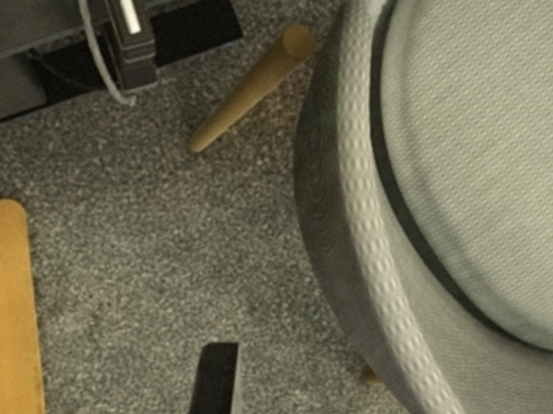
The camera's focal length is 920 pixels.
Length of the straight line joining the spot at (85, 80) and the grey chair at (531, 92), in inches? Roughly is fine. around 24 in
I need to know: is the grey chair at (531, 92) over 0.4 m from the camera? yes
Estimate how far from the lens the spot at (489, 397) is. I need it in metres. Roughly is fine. around 0.75 m
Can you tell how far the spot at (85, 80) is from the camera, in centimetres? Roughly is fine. around 120 cm
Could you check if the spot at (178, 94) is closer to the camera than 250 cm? yes
